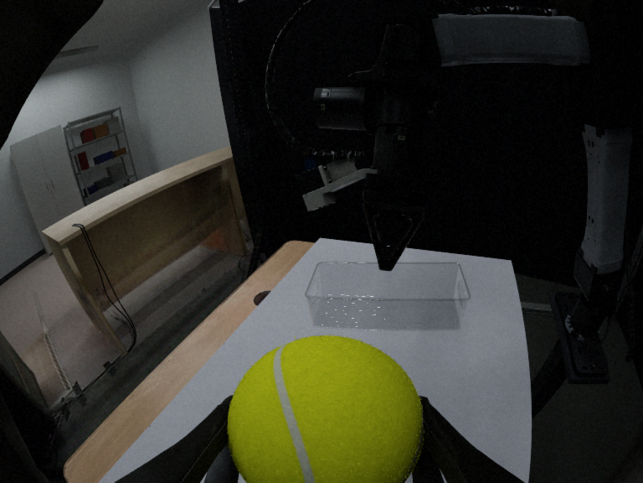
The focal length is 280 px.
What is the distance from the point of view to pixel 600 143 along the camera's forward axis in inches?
7.39

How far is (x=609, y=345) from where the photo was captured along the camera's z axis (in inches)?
32.05

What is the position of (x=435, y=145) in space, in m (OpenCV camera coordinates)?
(0.624, -0.524, 1.380)

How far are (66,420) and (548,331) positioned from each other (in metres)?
2.517

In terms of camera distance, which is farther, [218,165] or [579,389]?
[218,165]

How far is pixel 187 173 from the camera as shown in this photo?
161.0cm

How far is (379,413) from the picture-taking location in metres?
0.059

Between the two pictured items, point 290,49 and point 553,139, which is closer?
point 553,139

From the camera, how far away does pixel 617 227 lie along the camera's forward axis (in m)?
0.214

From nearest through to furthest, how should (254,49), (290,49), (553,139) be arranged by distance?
(553,139) → (290,49) → (254,49)

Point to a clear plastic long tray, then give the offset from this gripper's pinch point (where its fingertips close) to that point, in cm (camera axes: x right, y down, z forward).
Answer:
(439, 304), offset (17.6, 3.4, 30.0)

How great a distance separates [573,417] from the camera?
2.056ft

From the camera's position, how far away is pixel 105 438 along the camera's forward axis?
0.278 meters

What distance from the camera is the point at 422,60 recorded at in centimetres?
22.4

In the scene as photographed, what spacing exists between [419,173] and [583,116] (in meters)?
0.243

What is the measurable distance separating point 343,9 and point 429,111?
1393 millimetres

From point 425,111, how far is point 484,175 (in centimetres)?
136.7

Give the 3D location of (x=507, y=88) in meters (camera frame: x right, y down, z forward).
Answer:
(0.934, -0.766, 1.037)

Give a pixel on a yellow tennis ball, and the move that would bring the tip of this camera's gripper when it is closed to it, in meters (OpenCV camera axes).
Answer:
(374,423), offset (0.011, -0.017, -0.031)
